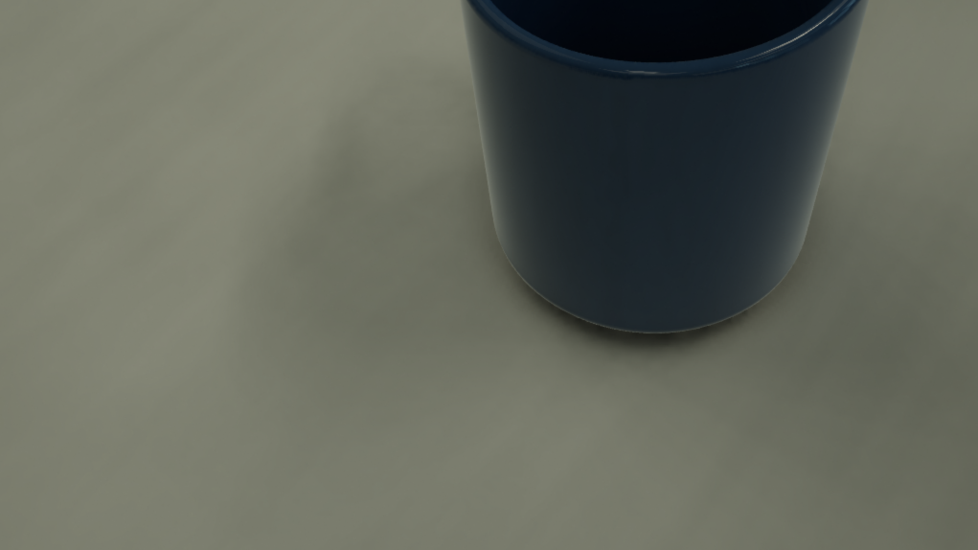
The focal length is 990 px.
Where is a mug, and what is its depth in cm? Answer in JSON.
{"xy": [685, 187], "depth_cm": 19.3}
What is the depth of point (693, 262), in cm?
21.3
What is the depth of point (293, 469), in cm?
23.9
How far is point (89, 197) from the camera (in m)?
0.31
